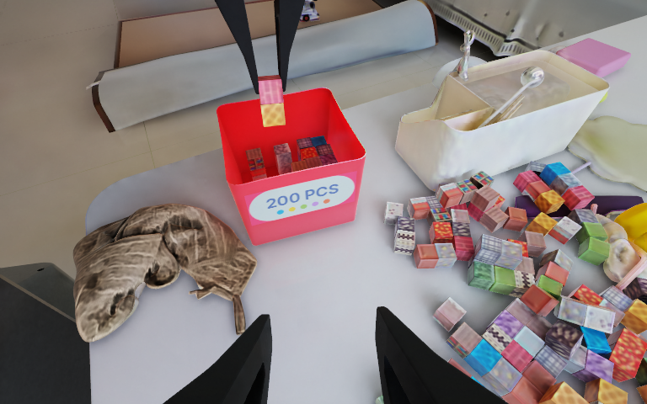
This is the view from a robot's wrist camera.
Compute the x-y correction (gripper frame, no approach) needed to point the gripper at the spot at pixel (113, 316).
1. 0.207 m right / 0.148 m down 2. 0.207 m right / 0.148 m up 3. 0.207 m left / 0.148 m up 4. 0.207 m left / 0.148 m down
4
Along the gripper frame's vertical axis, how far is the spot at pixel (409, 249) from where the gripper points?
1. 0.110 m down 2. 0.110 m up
1
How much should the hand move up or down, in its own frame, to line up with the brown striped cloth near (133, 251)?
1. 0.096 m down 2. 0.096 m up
1
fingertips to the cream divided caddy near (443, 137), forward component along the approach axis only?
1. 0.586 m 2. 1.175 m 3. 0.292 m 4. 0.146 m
3
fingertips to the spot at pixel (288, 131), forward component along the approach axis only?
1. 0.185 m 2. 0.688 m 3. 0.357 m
3
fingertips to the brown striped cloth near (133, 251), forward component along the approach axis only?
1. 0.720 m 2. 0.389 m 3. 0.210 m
3
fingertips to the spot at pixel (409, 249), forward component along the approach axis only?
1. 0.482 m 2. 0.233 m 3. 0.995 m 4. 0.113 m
2
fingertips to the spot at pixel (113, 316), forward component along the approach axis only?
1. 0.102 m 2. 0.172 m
2
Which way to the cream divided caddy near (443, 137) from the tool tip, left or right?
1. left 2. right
2
